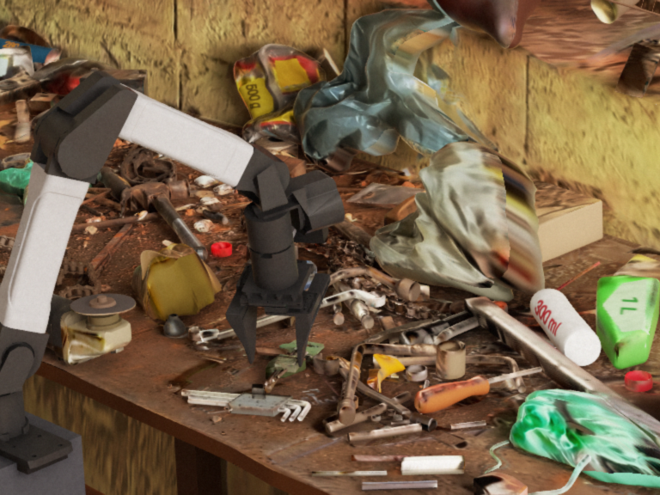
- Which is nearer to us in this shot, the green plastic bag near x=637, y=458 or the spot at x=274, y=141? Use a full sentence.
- In the depth comparison of the green plastic bag near x=637, y=458 and the spot at x=274, y=141, the closer one is the green plastic bag near x=637, y=458.
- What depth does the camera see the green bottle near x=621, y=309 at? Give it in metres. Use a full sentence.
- Relative to the camera, the green bottle near x=621, y=309 sits at a depth of 3.39 m.
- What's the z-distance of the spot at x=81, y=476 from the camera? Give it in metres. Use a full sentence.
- From the viewpoint of this photo, the spot at x=81, y=476 is 3.23 m away.
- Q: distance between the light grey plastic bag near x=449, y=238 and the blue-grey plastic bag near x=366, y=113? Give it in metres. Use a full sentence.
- The distance from the light grey plastic bag near x=449, y=238 to the blue-grey plastic bag near x=366, y=113 is 0.45 m.
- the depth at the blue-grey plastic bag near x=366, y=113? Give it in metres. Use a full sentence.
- The blue-grey plastic bag near x=366, y=113 is at a depth of 3.96 m.
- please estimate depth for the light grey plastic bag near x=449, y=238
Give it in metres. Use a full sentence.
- By my estimate, the light grey plastic bag near x=449, y=238 is 3.56 m from the camera.
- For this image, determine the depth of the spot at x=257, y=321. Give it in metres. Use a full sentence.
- In this image, the depth of the spot at x=257, y=321 is roughly 3.47 m.
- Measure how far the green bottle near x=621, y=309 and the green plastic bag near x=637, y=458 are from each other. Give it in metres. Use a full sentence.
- The straight-line distance between the green bottle near x=621, y=309 and the green plastic bag near x=637, y=458 is 0.38 m.
